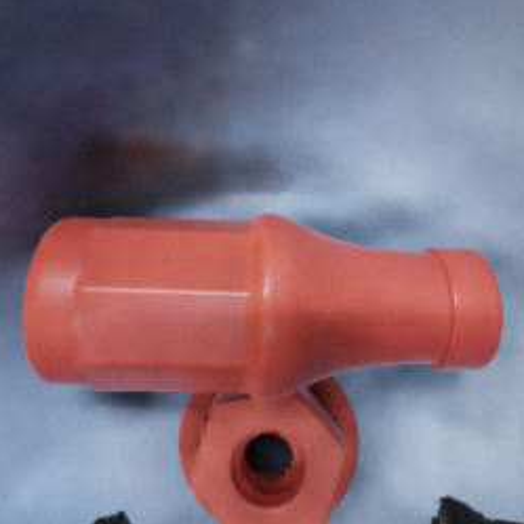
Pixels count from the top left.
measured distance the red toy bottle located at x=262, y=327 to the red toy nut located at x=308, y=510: 0.04 m
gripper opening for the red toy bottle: 0.03 m
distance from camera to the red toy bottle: 0.07 m
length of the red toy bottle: 0.07 m
